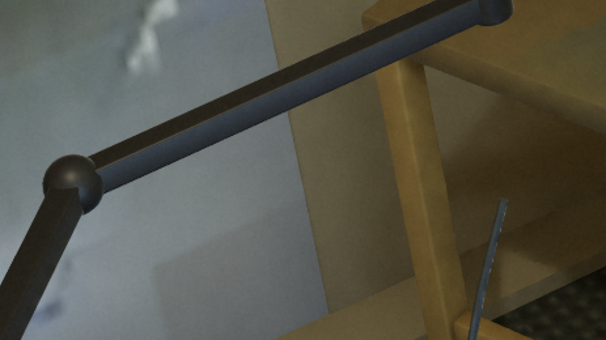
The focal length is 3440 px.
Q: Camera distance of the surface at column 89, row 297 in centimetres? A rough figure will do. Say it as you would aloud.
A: Three hundred seventy-four centimetres.
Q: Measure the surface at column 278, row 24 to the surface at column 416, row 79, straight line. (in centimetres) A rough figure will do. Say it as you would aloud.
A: Thirty-six centimetres.
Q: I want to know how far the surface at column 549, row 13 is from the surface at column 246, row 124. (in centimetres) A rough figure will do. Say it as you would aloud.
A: One hundred nine centimetres.
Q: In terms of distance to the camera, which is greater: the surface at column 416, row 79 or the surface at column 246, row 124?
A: The surface at column 416, row 79.
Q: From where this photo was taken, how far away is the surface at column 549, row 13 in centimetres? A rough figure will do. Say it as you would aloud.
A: Three hundred twenty-six centimetres.
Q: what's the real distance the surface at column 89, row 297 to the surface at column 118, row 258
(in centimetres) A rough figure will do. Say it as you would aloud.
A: Five centimetres.
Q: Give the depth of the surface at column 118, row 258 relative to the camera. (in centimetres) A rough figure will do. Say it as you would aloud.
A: Three hundred seventy-four centimetres.
